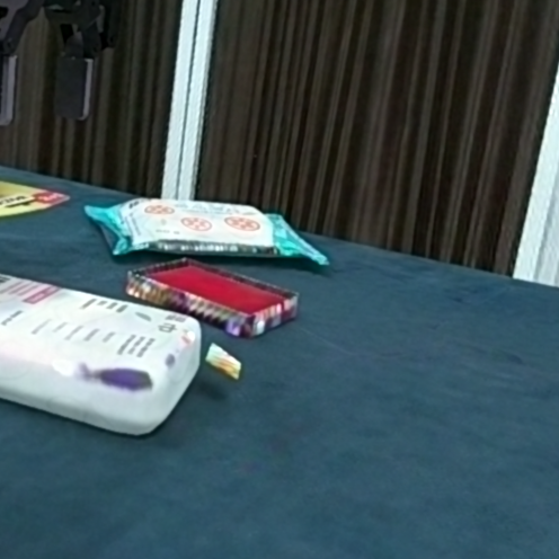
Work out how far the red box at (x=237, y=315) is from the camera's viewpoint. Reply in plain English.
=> The camera sees the red box at (x=237, y=315) at a depth of 589 mm.
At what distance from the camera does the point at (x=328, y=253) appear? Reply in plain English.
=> In this image, the depth of the point at (x=328, y=253) is roughly 881 mm.
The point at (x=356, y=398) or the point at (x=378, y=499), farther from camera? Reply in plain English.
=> When the point at (x=356, y=398) and the point at (x=378, y=499) are compared by camera distance, the farther is the point at (x=356, y=398).
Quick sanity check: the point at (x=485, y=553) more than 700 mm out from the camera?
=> no
